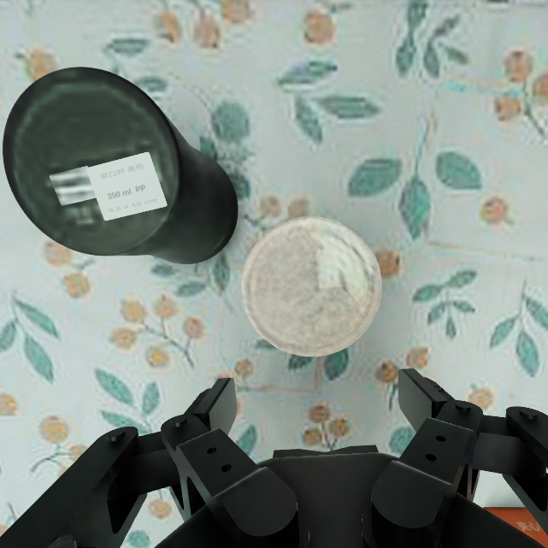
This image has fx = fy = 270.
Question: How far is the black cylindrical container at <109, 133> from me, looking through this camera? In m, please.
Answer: 0.124 m

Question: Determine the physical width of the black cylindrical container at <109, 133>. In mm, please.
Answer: 80 mm

